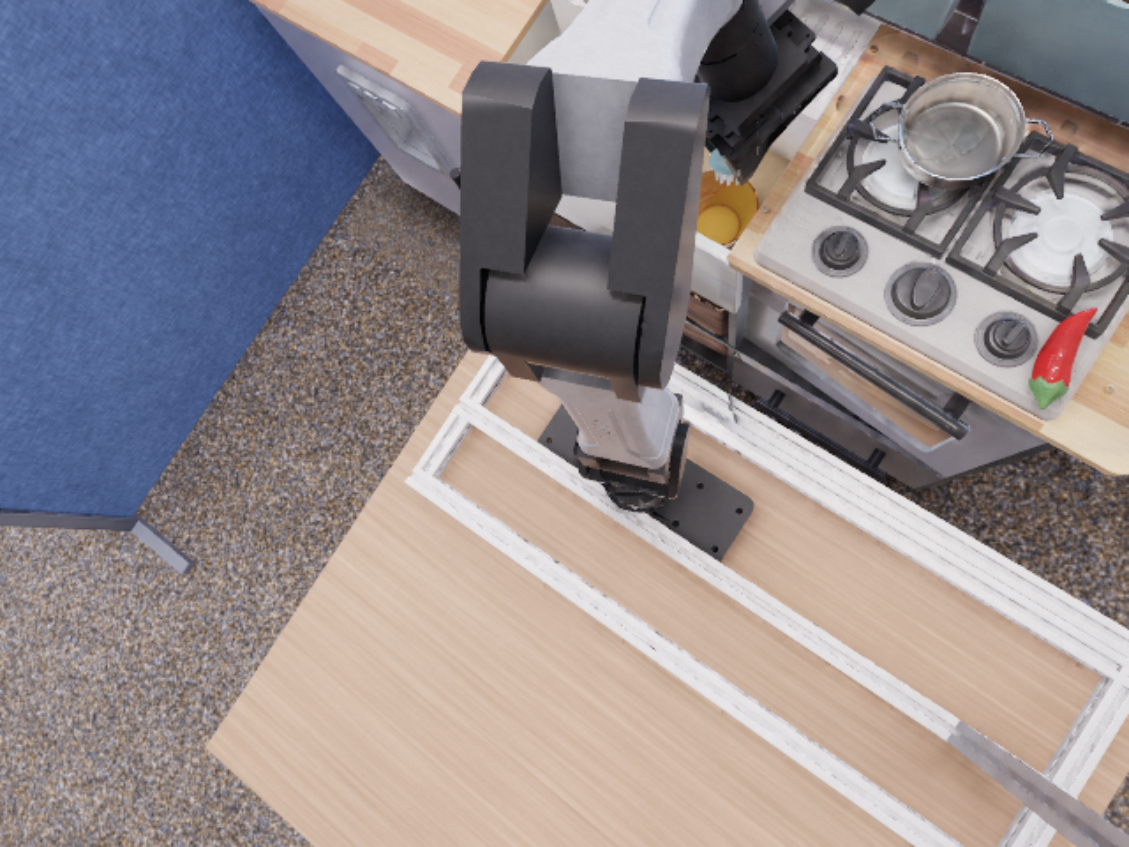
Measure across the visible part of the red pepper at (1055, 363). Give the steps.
Actual size ≈ 7.9 cm
Opposite edges: (1040, 407), (1072, 316)
Size in pixels = sqrt((1072 - 1040)^2 + (407 - 316)^2) = 96 px
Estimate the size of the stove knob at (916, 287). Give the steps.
Actual size ≈ 4.7 cm
Opposite edges: (903, 273), (941, 312)
Size in pixels = sqrt((941 - 903)^2 + (312 - 273)^2) = 54 px
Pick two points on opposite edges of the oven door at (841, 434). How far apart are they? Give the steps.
Actual size ≈ 31.6 cm
Opposite edges: (732, 368), (926, 485)
Size in pixels = sqrt((926 - 732)^2 + (485 - 368)^2) = 227 px
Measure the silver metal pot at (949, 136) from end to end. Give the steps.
Actual size ≈ 9.8 cm
Opposite edges: (938, 77), (982, 181)
Size in pixels = sqrt((982 - 938)^2 + (181 - 77)^2) = 113 px
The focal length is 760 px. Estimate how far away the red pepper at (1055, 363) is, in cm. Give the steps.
Distance = focal length * actual size / size in pixels = 760 * 7.9 / 96 = 62.5 cm
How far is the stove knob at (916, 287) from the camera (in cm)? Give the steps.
Distance = focal length * actual size / size in pixels = 760 * 4.7 / 54 = 66.1 cm
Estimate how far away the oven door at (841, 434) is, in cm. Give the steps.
Distance = focal length * actual size / size in pixels = 760 * 31.6 / 227 = 105.8 cm
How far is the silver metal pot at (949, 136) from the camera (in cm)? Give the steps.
Distance = focal length * actual size / size in pixels = 760 * 9.8 / 113 = 65.9 cm
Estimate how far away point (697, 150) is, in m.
0.28
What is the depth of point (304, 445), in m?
1.36
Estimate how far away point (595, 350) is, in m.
0.31
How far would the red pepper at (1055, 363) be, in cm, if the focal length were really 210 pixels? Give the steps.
Distance = focal length * actual size / size in pixels = 210 * 7.9 / 96 = 17.3 cm
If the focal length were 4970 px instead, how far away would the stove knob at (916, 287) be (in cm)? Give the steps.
Distance = focal length * actual size / size in pixels = 4970 * 4.7 / 54 = 432.6 cm
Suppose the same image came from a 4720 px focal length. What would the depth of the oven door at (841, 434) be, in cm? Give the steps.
Distance = focal length * actual size / size in pixels = 4720 * 31.6 / 227 = 657.1 cm
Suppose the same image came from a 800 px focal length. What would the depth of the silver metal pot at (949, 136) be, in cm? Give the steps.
Distance = focal length * actual size / size in pixels = 800 * 9.8 / 113 = 69.4 cm
